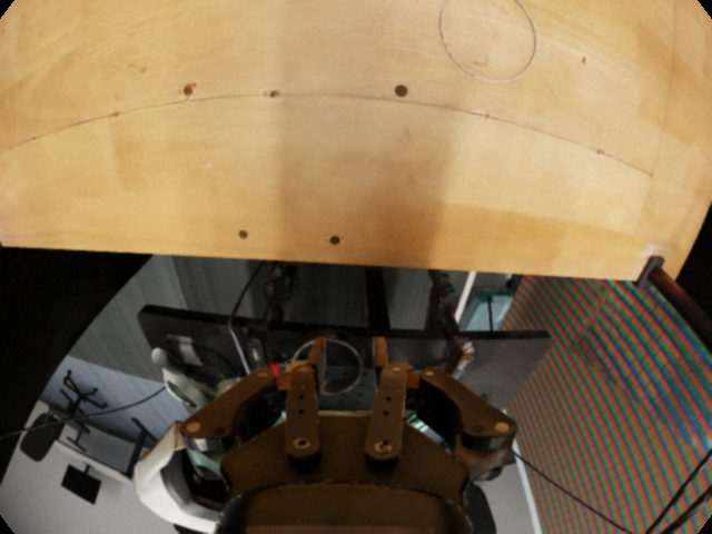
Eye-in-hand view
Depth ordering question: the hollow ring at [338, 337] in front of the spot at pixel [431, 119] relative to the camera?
nope
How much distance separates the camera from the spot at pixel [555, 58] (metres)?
Estimated at 0.158m.
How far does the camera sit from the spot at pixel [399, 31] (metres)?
Somewhere near 0.159m.
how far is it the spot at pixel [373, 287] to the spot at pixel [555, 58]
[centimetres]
Just about 98.1cm.
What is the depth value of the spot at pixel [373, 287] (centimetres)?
Somewhere near 110.5cm.
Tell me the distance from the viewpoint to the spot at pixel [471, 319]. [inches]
Roughly 52.9in from the viewpoint.
